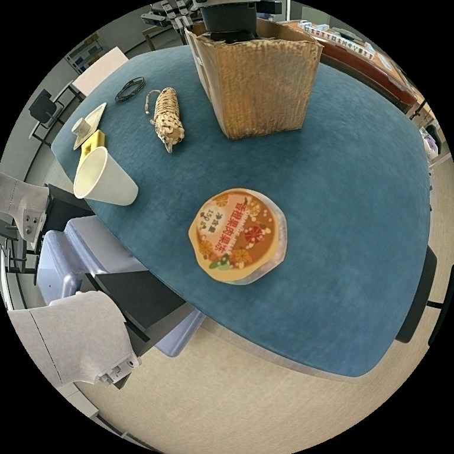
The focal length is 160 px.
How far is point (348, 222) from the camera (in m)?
0.18
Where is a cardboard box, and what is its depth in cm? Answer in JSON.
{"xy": [261, 90], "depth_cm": 13.8}
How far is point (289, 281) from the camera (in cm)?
18.2
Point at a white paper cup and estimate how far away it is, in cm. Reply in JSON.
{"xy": [96, 183], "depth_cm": 13.9}
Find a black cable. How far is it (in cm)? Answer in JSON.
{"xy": [132, 82], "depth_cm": 33.1}
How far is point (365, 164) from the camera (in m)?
0.19
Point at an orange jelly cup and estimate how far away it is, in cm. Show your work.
Pixel: (237, 243)
Endpoints: (198, 262), (279, 208)
Apparent size = sqrt((279 - 198)^2 + (262 - 208)^2) = 97 px
Physical size: about 9.0 cm
Depth = focal length * physical size / apparent size = 160 * 9.0 / 97 = 14.8 cm
